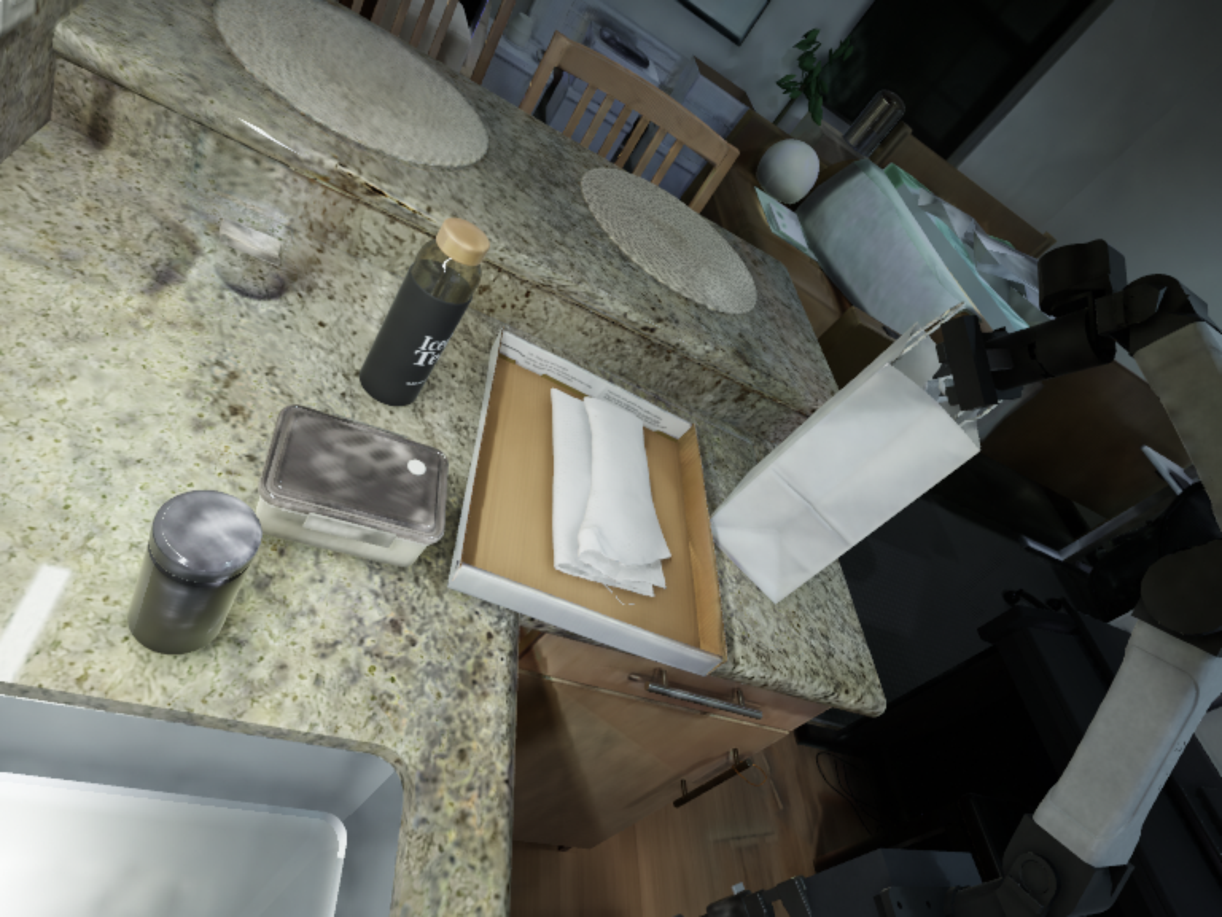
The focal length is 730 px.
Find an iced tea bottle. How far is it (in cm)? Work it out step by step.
Pixel: (435, 282)
Edges: (389, 310), (446, 343)
Span in pixels = √((446 - 389)² + (343 - 310)²) = 66 px
Actual span ≈ 6.8 cm
Distance = focal length · actual span / span in pixels = 730 · 6.8 / 66 = 75.2 cm
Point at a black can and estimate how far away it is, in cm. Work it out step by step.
Pixel: (199, 593)
Edges: (144, 551), (236, 594)
Span in pixels = √((236 - 144)² + (594 - 551)²) = 102 px
Actual span ≈ 6.8 cm
Distance = focal length · actual span / span in pixels = 730 · 6.8 / 102 = 48.7 cm
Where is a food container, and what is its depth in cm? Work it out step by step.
Pixel: (317, 476)
Edges: (264, 465), (445, 508)
Span in pixels = √((445 - 264)² + (508 - 465)²) = 186 px
Actual span ≈ 16.3 cm
Distance = focal length · actual span / span in pixels = 730 · 16.3 / 186 = 64.0 cm
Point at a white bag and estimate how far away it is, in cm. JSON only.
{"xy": [842, 492], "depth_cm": 90.8}
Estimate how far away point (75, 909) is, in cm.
54.8
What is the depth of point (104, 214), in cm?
79.2
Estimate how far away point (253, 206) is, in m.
0.924
